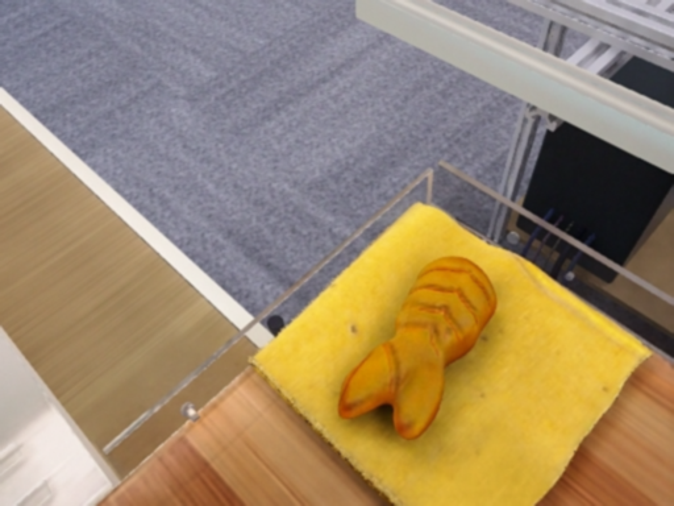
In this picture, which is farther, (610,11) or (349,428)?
(610,11)

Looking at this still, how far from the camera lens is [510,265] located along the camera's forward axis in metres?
0.226

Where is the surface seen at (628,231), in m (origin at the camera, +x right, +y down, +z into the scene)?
(0.370, -0.028, 0.733)

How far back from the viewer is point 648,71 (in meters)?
0.686

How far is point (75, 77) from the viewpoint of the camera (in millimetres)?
1307

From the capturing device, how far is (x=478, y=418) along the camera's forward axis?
0.196m

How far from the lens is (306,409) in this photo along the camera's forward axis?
20.1 centimetres

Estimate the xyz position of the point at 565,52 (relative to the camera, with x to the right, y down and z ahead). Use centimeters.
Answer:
(50.3, -44.2, 127.2)

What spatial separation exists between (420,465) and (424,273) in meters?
0.067

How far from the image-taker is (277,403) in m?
0.209

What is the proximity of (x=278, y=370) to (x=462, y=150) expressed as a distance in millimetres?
970

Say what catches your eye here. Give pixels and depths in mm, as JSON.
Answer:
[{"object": "orange-brown striped toy", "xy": [423, 332], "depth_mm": 194}]

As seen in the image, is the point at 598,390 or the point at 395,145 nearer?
the point at 598,390

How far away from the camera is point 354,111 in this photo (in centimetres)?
119.3

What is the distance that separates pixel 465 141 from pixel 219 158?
48.2cm

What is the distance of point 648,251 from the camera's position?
33.52 inches

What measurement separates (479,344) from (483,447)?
38mm

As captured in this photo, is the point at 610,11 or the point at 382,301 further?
the point at 610,11
